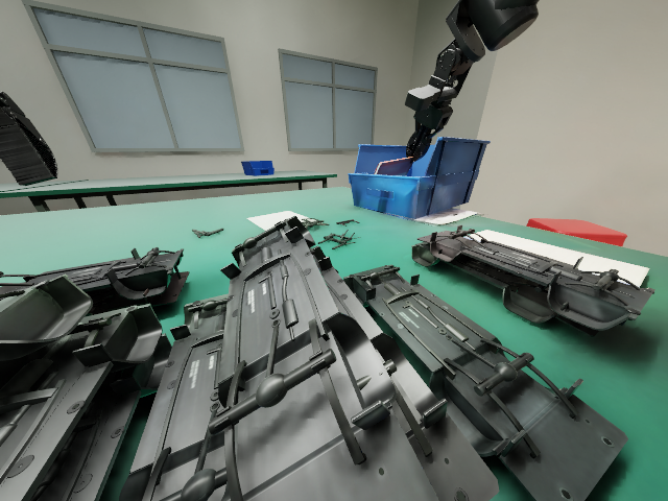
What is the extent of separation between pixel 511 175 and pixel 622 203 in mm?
610

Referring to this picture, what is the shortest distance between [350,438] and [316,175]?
221.1 centimetres

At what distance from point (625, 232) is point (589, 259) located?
65.20 inches

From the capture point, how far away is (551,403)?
0.395 feet

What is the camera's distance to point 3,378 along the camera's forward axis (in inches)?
3.96

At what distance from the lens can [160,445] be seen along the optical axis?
100 millimetres

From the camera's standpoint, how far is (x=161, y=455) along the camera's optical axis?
0.096 meters

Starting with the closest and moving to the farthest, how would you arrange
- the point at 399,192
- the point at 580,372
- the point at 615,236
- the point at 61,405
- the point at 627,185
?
the point at 61,405 < the point at 580,372 < the point at 399,192 < the point at 615,236 < the point at 627,185

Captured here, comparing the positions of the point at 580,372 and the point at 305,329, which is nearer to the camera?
the point at 305,329

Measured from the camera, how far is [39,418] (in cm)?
8.4

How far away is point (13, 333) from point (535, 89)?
2371 mm

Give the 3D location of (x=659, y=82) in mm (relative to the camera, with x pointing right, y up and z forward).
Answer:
(1661, 856, 1032)

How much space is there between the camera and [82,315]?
109mm

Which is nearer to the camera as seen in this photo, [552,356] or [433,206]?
[552,356]

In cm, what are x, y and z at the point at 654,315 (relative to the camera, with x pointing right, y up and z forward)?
(32.6, -6.6, 20.5)

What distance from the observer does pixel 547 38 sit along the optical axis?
4.365ft

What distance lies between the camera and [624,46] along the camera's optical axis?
3.593ft
